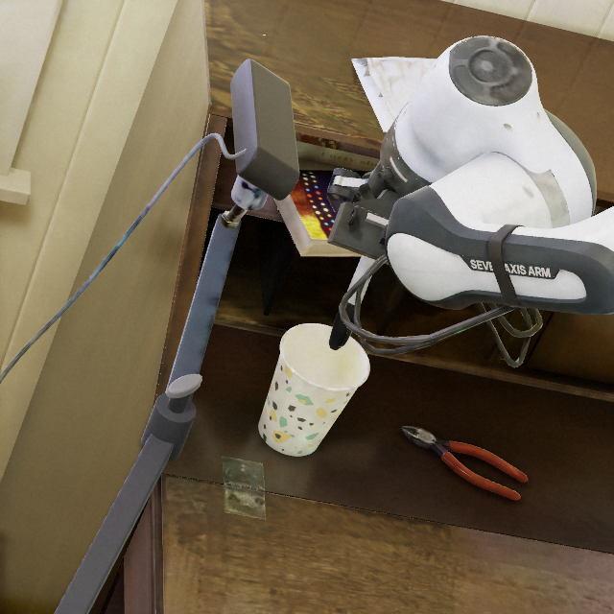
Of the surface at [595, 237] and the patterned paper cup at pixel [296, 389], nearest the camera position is the surface at [595, 237].
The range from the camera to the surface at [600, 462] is 2.52 m.
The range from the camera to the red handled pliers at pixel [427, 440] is 2.44 m.
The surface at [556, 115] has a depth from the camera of 2.49 m.
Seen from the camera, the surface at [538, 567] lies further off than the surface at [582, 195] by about 0.39 m.
